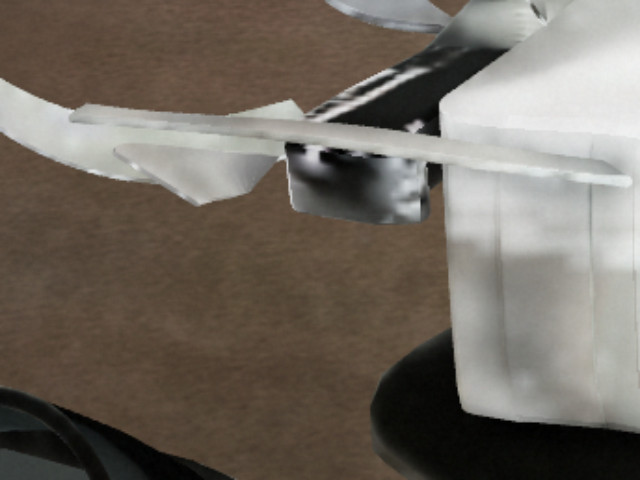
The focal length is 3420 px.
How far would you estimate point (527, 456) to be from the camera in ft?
2.925

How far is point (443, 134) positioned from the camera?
0.877m

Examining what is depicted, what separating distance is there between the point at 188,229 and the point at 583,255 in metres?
1.168

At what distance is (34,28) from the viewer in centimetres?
229.4

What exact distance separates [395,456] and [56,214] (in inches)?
44.57

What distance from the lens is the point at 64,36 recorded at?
7.481ft

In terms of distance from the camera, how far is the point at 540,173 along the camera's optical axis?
33.59 inches

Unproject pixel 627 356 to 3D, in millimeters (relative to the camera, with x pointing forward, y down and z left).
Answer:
(871, 30, -78)

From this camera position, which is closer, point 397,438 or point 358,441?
point 397,438

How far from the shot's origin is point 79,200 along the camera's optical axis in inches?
81.34

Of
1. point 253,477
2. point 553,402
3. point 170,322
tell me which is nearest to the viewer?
point 553,402

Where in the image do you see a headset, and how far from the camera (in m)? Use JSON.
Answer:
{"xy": [633, 281], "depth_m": 0.862}

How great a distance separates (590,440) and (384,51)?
4.431 ft

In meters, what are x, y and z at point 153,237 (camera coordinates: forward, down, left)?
(2.018, -0.002, 0.098)

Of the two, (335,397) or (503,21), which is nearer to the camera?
(503,21)

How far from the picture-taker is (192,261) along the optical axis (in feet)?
6.522

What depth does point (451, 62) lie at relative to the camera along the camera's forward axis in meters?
0.922

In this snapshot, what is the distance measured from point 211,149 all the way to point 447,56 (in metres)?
0.069
